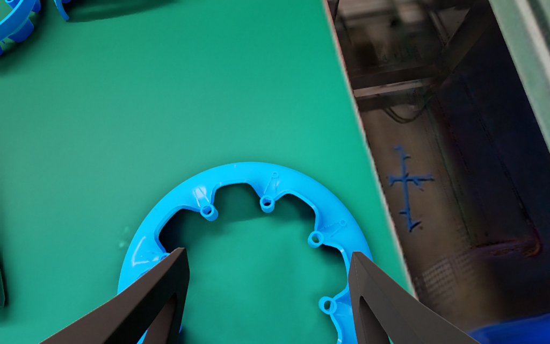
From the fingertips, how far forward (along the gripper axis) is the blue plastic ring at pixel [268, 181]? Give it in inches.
3.0 inches
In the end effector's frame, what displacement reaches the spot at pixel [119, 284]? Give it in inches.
3.3 inches to the left / 2.1 inches down / 1.4 inches forward
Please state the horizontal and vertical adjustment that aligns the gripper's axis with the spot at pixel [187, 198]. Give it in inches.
2.0 inches to the left / 0.7 inches down
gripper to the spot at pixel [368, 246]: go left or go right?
right
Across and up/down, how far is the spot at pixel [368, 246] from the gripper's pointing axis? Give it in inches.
2.2 inches to the right / 1.5 inches down
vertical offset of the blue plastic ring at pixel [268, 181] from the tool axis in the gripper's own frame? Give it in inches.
0.4 inches down
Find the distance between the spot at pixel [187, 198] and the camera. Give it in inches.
7.1 inches
